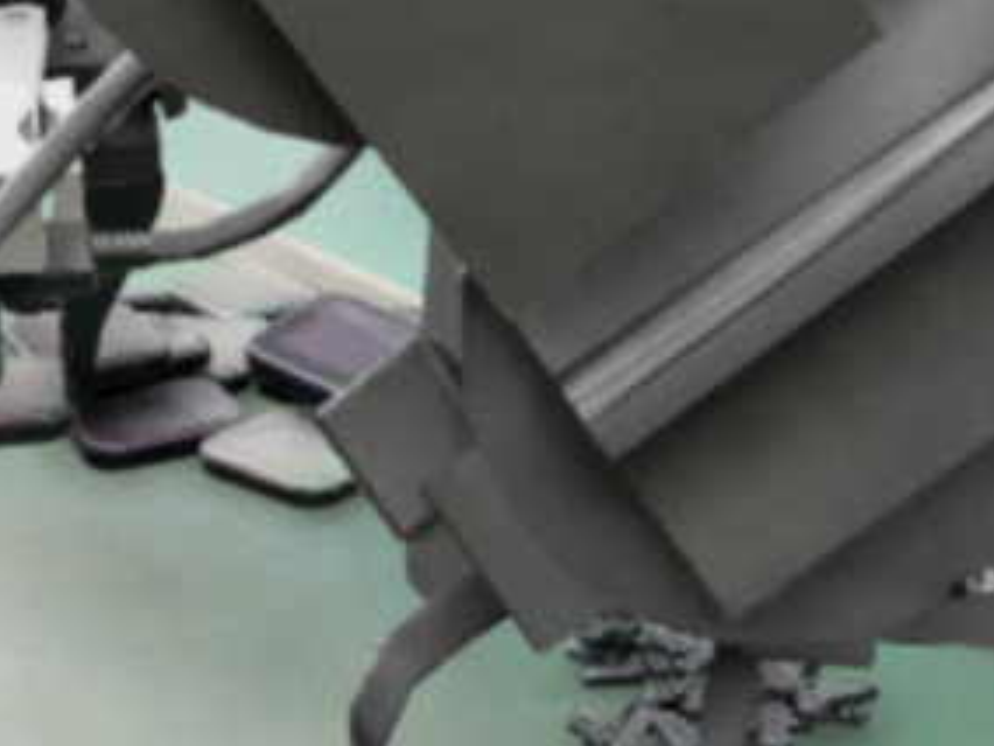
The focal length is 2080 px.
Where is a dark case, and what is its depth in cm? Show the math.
Position in the image: (138, 432)
Opposite edges: (70, 446), (237, 404)
Size in the image = √((237 - 70)² + (446 - 404)²) = 172 px
Actual size ≈ 4.5 cm
Distance from the camera = focal length × actual size / size in the image = 2080 × 4.5 / 172 = 54.4 cm
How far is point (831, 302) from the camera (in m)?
0.17
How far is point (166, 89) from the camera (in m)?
0.41
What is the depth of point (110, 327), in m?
0.56
